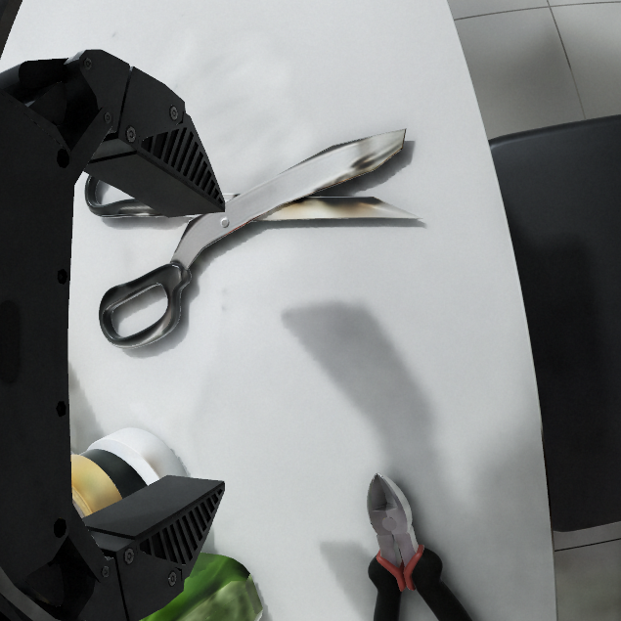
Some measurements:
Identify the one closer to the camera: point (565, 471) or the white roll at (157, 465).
The white roll at (157, 465) is closer to the camera.
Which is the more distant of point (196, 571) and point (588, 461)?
My answer is point (588, 461).
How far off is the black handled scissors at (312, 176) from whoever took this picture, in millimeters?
225 millimeters, roughly.
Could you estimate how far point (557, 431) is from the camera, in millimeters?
Approximately 556 millimeters.
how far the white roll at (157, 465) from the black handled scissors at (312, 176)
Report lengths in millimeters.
Roughly 185 millimeters in a straight line.
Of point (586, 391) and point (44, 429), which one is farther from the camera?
That would be point (586, 391).
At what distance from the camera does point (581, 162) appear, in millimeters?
It's about 515 millimeters away.
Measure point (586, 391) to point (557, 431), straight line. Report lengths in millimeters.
Looks like 67 millimeters.
